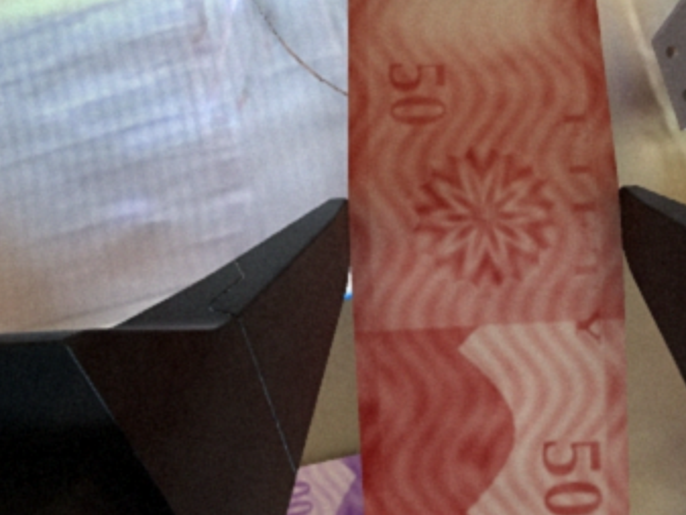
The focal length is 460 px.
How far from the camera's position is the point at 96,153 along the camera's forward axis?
22.0cm

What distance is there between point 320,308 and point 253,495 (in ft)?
0.104

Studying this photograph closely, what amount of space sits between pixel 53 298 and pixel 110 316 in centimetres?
2.5

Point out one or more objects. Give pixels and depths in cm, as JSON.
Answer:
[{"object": "red banknote", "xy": [461, 255], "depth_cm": 10.5}]

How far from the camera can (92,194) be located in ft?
0.721

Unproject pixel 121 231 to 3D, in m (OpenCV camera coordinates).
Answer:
(-0.084, -0.013, 0.215)

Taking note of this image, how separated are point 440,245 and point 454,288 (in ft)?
0.035

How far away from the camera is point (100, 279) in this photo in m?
0.215

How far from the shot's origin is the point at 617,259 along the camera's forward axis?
0.096 meters

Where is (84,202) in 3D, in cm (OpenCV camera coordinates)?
(-9.9, -2.5, 22.0)

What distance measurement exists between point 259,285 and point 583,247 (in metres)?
0.072

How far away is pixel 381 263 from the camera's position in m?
0.110

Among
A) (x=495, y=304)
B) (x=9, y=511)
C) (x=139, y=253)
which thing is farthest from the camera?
(x=139, y=253)

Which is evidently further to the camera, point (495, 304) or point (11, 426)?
point (495, 304)

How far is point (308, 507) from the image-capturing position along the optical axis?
0.205 m

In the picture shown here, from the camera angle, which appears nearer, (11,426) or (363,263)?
(11,426)

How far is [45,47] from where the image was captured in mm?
226

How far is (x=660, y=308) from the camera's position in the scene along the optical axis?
0.268ft
